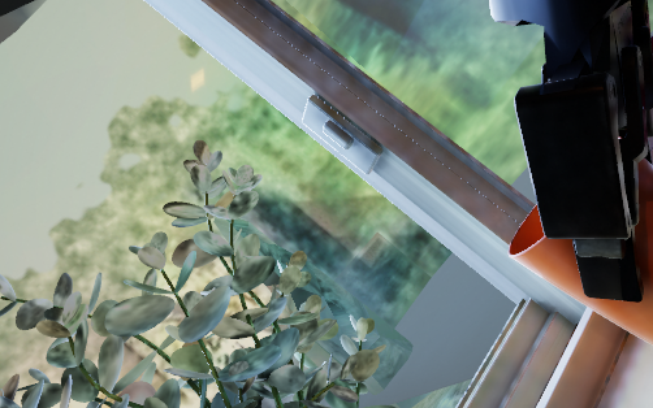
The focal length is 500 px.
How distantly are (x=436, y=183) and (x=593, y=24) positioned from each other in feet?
0.548

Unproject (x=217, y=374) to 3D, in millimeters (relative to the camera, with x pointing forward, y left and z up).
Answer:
(156, 34, -53)

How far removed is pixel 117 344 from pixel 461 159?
249mm

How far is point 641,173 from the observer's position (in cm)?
21.3

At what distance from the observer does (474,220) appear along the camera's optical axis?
1.061ft

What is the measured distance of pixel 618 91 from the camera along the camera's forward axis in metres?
0.184

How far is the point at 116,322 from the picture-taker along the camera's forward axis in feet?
0.474

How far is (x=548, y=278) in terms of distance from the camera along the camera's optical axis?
0.779 feet

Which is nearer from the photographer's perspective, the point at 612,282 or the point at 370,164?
the point at 612,282

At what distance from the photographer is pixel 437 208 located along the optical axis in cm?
34.0

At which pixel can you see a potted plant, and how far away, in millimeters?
(245, 368), 157 millimeters

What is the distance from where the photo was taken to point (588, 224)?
17.3 cm

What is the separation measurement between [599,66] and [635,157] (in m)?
0.039

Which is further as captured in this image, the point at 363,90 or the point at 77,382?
the point at 363,90

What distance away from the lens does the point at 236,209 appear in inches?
7.14

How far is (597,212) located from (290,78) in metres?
0.235

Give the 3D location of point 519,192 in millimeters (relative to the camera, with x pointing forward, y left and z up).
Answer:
(329, -128, 7)

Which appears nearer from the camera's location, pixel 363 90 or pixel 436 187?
pixel 436 187
